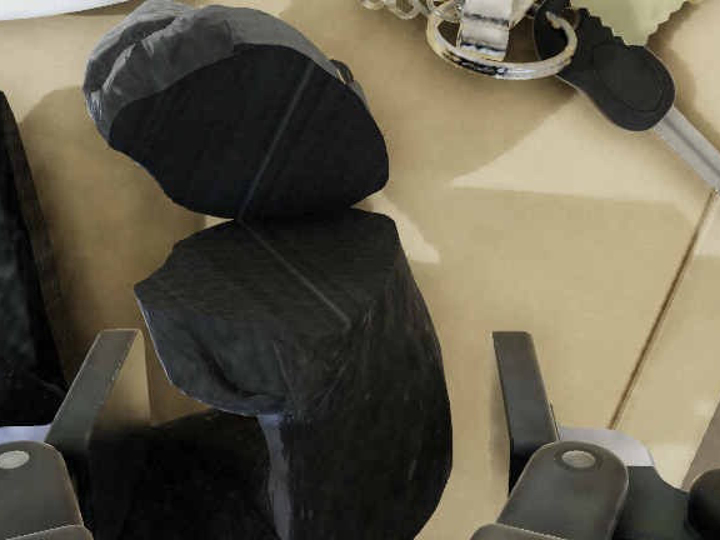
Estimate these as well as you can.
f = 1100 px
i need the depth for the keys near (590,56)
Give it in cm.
about 20.8 cm
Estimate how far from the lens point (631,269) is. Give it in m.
about 0.224 m
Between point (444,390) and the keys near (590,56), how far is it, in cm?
about 7.4 cm
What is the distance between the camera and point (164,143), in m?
about 0.158 m
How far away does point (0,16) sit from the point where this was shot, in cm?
about 18.9 cm
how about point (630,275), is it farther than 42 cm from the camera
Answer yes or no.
no
